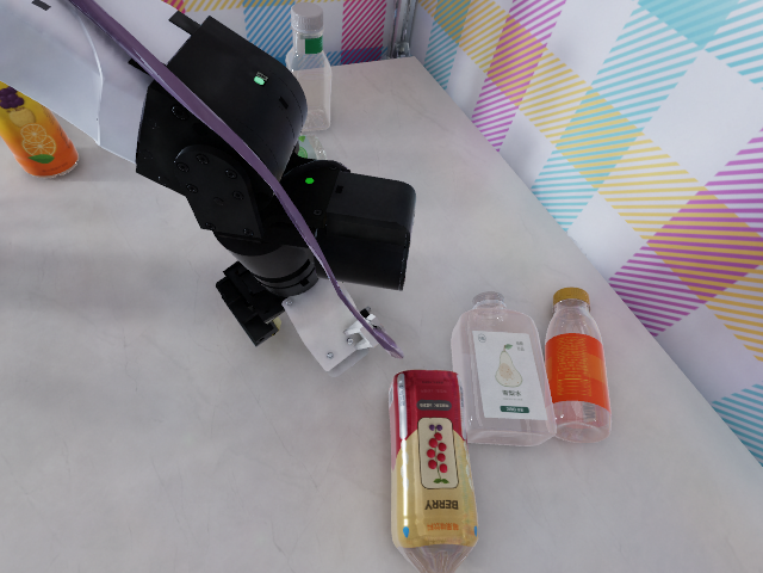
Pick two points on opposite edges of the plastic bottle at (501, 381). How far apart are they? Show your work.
Physical size ≈ 14.7 cm
Endpoints: (485, 299), (514, 445)
Size in pixels = sqrt((514 - 485)^2 + (445 - 299)^2) = 149 px
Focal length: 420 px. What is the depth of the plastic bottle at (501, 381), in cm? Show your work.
Distance = focal length * physical size / size in pixels = 420 * 14.7 / 149 = 41.4 cm
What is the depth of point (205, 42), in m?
0.20
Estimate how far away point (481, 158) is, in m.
0.66
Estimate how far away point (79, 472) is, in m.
0.36
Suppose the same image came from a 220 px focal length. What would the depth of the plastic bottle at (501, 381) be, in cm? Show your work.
Distance = focal length * physical size / size in pixels = 220 * 14.7 / 149 = 21.7 cm
